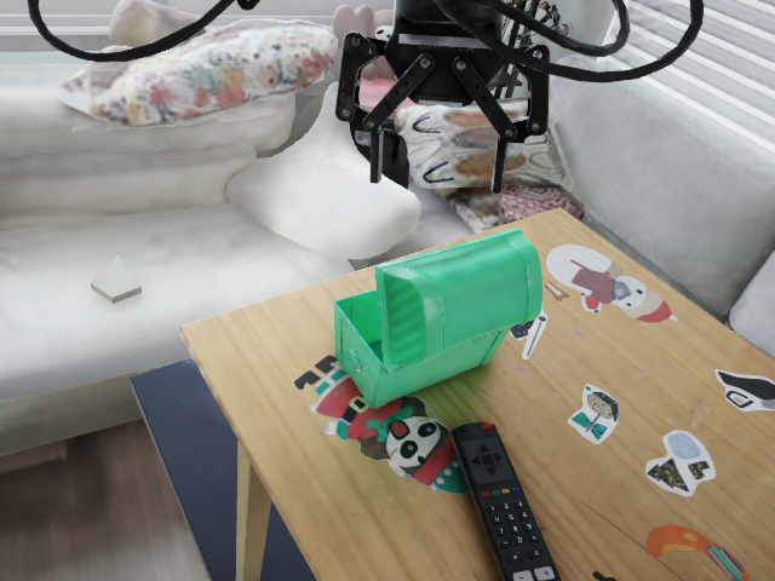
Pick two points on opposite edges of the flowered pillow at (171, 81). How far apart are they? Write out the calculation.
True span: about 65.8 cm
Opposite edges: (75, 108), (336, 37)
Span in pixels = sqrt((336 - 75)^2 + (108 - 37)^2) = 270 px
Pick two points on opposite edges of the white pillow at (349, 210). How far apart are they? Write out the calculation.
True span: about 35.2 cm
Opposite edges: (289, 147), (387, 250)
Span in pixels = sqrt((387 - 289)^2 + (250 - 147)^2) = 142 px
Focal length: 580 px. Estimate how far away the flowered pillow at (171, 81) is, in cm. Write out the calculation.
Depth = focal length * true span / span in pixels = 580 * 65.8 / 270 = 141.3 cm
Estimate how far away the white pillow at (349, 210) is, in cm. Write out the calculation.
Depth = focal length * true span / span in pixels = 580 * 35.2 / 142 = 143.8 cm
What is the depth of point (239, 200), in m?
1.51
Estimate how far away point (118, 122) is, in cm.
133.0
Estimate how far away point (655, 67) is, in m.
0.30
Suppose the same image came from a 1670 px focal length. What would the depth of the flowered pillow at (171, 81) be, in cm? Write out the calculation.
Depth = focal length * true span / span in pixels = 1670 * 65.8 / 270 = 407.0 cm
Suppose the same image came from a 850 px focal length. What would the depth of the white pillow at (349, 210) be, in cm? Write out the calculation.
Depth = focal length * true span / span in pixels = 850 * 35.2 / 142 = 210.7 cm
